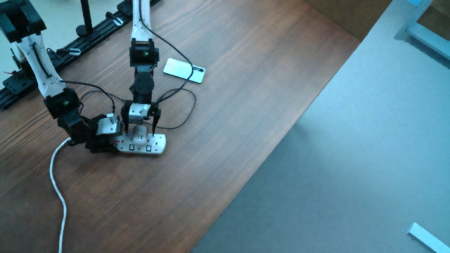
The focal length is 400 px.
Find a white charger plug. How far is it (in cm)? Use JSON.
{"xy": [140, 138], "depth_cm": 125.1}
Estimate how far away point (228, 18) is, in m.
1.628
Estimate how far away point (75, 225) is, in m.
1.153
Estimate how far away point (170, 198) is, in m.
1.235
